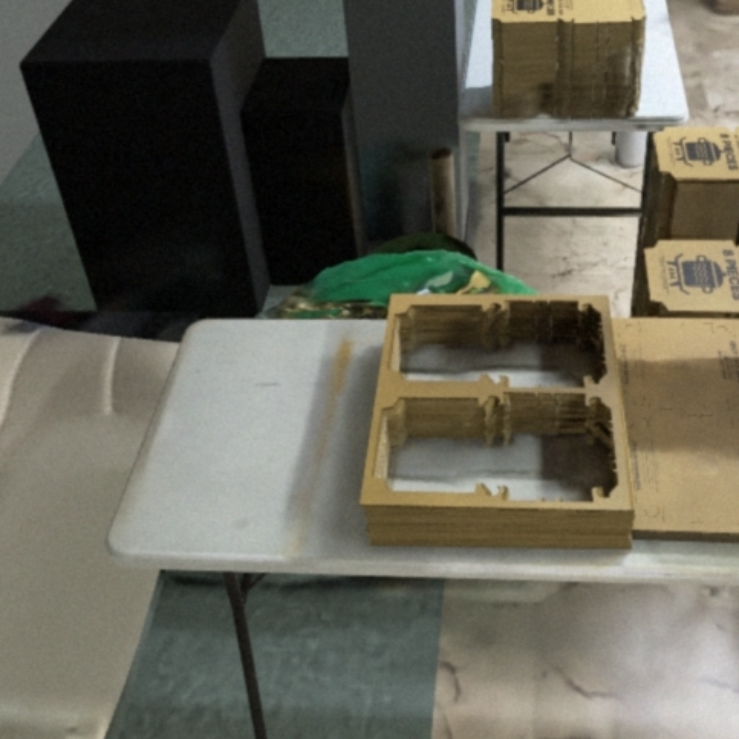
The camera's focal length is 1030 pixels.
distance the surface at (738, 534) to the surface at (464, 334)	0.63 m.
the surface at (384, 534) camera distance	1.62 m.
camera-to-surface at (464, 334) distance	1.96 m.
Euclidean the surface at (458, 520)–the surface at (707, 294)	0.58 m.
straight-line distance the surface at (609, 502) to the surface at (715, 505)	0.20 m.
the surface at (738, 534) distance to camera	1.57 m.
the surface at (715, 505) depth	1.61 m.
